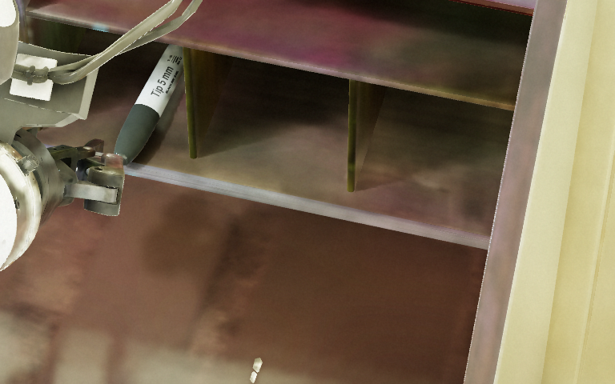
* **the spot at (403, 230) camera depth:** 1.64 m.
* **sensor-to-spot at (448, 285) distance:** 1.61 m.
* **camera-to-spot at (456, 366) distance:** 1.57 m.
